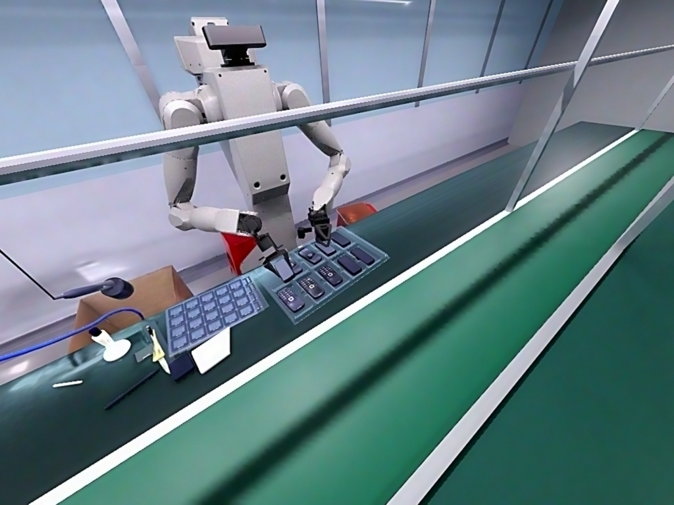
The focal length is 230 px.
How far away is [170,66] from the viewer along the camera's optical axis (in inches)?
52.27

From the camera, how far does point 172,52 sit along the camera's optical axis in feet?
4.281

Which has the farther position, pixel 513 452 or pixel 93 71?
pixel 93 71

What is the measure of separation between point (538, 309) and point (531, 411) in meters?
0.363

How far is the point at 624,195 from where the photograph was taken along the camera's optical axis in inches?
52.34

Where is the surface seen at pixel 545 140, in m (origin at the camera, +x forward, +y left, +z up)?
(1.015, -0.922, 0.495)

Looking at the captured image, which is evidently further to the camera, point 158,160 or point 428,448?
point 158,160

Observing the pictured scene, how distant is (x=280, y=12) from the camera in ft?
4.890

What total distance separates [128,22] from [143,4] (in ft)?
0.380

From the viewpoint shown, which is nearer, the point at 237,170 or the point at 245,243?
the point at 237,170

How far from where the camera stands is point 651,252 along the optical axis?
0.975 meters

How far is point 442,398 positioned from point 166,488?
67.6 centimetres

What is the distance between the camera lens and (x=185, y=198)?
1.011 m

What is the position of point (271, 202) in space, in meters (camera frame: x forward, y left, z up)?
(1.116, 0.318, 0.241)

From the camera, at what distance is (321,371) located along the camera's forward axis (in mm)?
676

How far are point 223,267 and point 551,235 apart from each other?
232.4 centimetres

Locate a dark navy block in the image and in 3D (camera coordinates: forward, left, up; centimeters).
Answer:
(175,368), at (68.3, 48.0, -34.5)

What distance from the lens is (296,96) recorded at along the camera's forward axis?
37.50 inches
